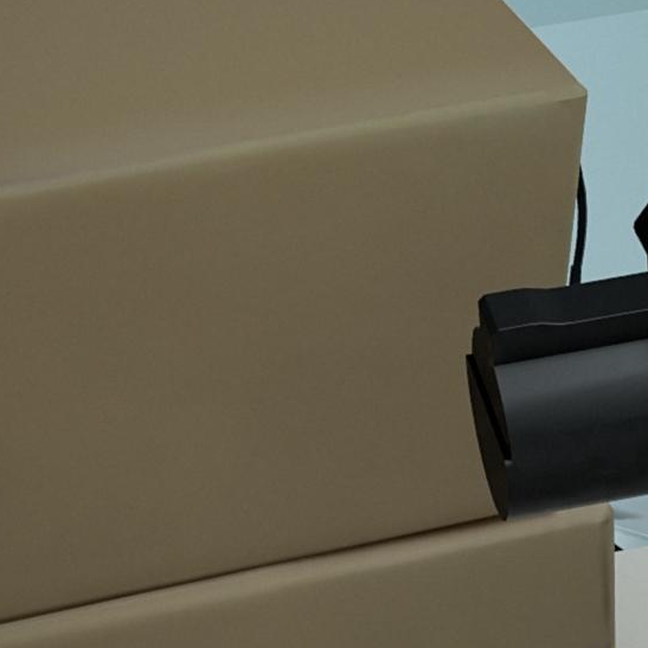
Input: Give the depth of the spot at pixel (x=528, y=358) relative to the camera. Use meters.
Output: roughly 0.586 m
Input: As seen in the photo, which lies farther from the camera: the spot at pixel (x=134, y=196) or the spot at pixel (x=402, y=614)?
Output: the spot at pixel (x=402, y=614)
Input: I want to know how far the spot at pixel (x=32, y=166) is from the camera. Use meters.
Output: roughly 0.651 m
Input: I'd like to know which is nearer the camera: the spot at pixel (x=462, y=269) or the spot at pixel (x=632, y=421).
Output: the spot at pixel (x=632, y=421)
